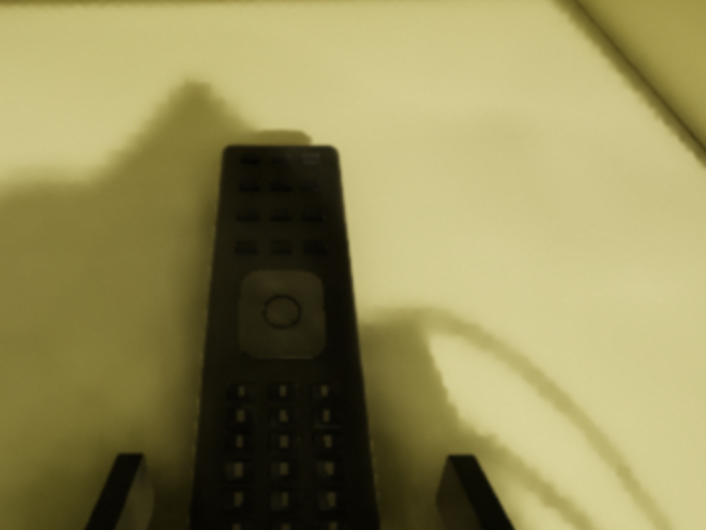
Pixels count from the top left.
Q1. how far away is the black remote at (271, 495) from the camera in this shot
I need it in cm.
A1. In camera coordinates, the black remote at (271, 495) has a depth of 10 cm.

Q2. how far away is pixel (677, 77) from the camera in this shot
I need it in cm.
A2. In camera coordinates, pixel (677, 77) has a depth of 30 cm.

Q3. how far away is pixel (403, 308) from the camera in this shot
I need it in cm.
A3. In camera coordinates, pixel (403, 308) has a depth of 18 cm.

Q4. how far away is pixel (255, 479) from the camera in this shot
I need it in cm.
A4. In camera coordinates, pixel (255, 479) has a depth of 11 cm.

